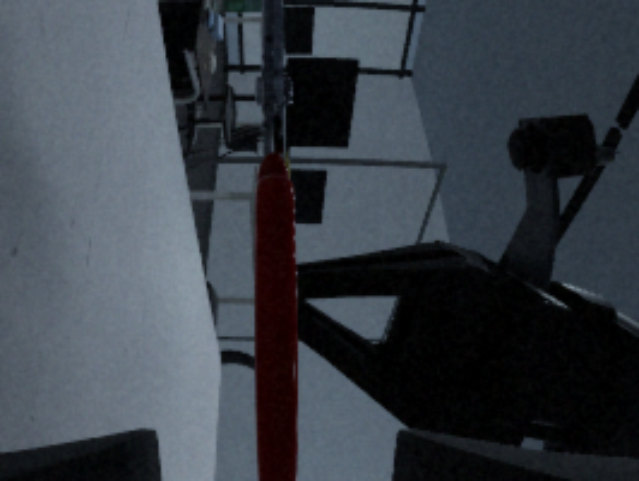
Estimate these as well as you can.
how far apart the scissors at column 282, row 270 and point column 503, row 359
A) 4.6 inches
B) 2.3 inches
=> A)
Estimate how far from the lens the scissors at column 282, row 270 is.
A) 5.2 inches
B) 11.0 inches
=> A)
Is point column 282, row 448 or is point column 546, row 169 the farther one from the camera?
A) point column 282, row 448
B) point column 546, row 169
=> B)
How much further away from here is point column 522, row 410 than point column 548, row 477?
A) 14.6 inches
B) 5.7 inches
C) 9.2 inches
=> B)
